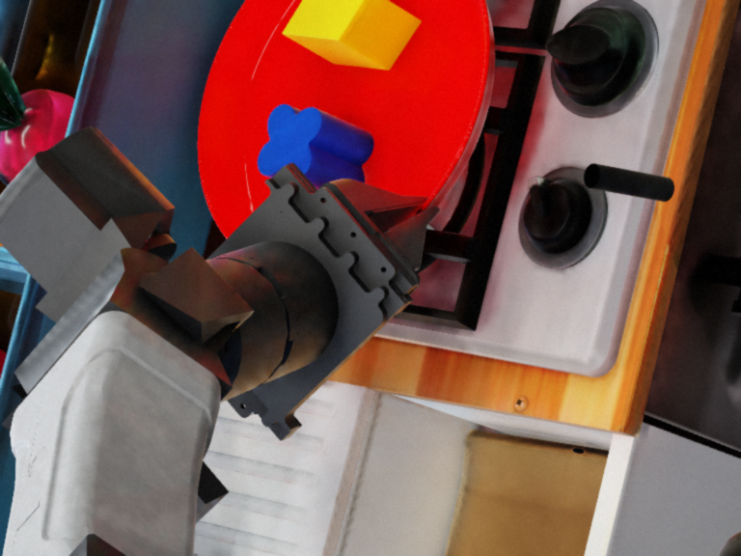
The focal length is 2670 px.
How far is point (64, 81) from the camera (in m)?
1.34
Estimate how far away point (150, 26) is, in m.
1.31
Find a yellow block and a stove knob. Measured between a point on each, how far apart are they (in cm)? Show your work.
Yellow block: pixel (362, 45), depth ≈ 126.7 cm
Stove knob: pixel (601, 47), depth ≈ 124.9 cm
Gap in the image plane ≈ 11.2 cm
Depth gap = 126.7 - 124.9 = 1.8 cm
Total distance = √(gap in the image plane² + depth gap²) = √(11.2² + 1.8²) = 11.3 cm
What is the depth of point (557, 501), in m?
1.36
